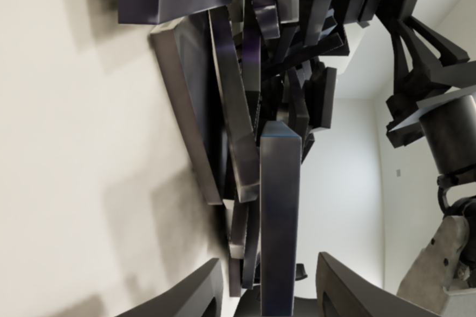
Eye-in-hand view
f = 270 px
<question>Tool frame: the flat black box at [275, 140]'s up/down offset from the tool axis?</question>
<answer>40 millimetres up.</answer>
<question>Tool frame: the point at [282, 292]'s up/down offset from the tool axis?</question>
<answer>34 millimetres down.</answer>
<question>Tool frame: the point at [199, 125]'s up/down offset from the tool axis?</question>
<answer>32 millimetres up.</answer>
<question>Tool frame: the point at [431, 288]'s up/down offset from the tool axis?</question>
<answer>101 millimetres down.</answer>
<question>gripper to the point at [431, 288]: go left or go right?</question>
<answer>Right.</answer>
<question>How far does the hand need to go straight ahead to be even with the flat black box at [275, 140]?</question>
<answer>30 millimetres.</answer>
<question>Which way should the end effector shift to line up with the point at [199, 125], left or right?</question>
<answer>Left.</answer>
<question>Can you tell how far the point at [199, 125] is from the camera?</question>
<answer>197 millimetres.</answer>
